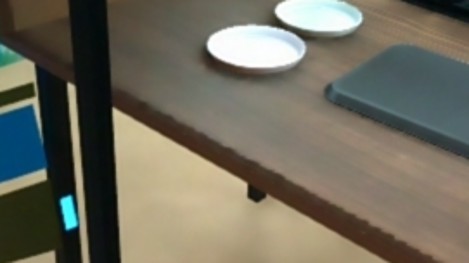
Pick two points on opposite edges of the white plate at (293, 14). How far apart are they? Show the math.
True size ≈ 18.3 cm
Opposite edges: (275, 13), (359, 21)
Size in the image = √((359 - 275)² + (21 - 13)²) = 84 px
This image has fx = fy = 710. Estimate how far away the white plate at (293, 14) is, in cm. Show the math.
Distance = focal length × true size / size in the image = 710 × 18.3 / 84 = 154.7 cm
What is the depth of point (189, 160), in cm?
236.9
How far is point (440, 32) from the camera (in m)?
1.545
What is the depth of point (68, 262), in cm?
162.2
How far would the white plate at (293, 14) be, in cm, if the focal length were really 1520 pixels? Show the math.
Distance = focal length × true size / size in the image = 1520 × 18.3 / 84 = 331.1 cm
